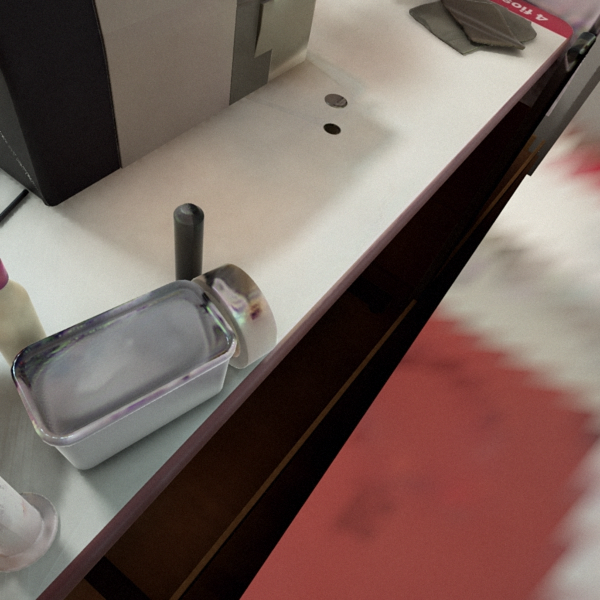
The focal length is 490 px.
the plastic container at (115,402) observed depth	0.26 m
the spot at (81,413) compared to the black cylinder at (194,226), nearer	the spot at (81,413)
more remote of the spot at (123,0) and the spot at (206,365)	the spot at (123,0)
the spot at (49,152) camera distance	0.37 m
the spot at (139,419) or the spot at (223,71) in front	the spot at (139,419)
